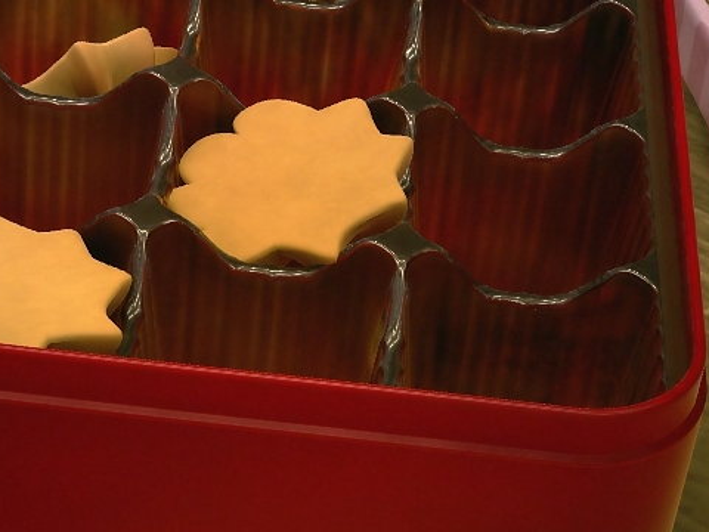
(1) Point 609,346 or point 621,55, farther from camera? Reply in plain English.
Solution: Point 621,55.
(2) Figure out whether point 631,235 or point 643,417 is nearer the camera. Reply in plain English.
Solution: I'd say point 643,417.
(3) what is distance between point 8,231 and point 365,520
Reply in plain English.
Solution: approx 7.9 cm
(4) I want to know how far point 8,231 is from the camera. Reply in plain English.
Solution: I'd say 36.9 cm.
